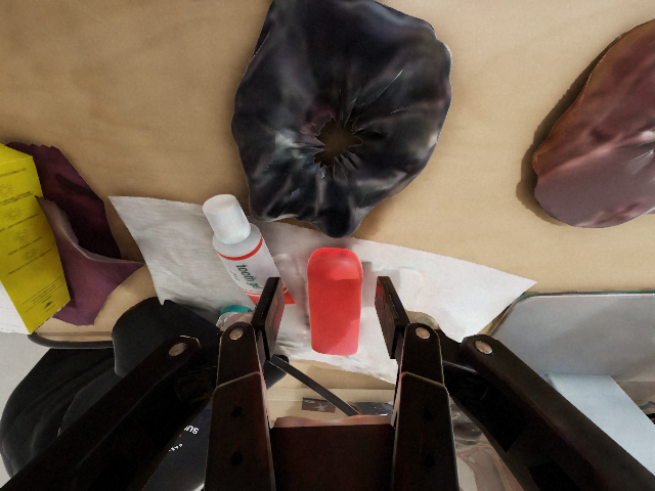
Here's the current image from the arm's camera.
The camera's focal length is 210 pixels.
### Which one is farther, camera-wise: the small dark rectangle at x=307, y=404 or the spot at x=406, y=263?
the small dark rectangle at x=307, y=404

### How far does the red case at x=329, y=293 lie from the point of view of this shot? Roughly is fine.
14 cm

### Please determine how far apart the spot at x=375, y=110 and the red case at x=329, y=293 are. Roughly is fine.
10 cm

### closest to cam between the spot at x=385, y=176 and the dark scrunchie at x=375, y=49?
the dark scrunchie at x=375, y=49

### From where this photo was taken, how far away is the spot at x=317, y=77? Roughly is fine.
8 cm

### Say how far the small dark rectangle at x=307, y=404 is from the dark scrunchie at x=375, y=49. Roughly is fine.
36 cm

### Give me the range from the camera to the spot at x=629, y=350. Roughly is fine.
20 cm

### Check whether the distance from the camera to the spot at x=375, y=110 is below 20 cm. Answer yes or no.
yes

